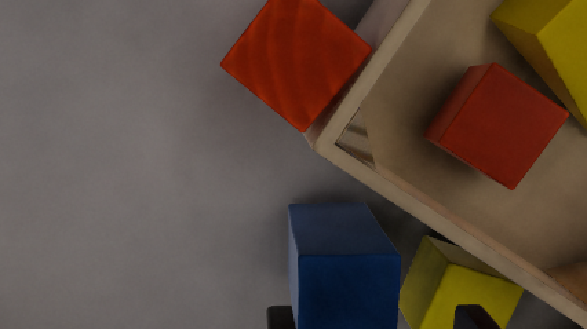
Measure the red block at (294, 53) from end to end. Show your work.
Physical span ≈ 2.9 cm
Opposite edges: (252, 19), (339, 90)
Span in the image = √((339 − 252)² + (90 − 19)²) = 112 px
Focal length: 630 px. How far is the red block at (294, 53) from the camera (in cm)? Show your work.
Depth = focal length × physical span ÷ span in the image = 630 × 2.9 ÷ 112 = 16.3 cm
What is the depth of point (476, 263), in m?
0.223
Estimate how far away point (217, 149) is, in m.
0.229
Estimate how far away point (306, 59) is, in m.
0.163
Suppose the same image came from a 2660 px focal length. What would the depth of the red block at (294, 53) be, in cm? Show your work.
Depth = focal length × physical span ÷ span in the image = 2660 × 2.9 ÷ 112 = 68.9 cm
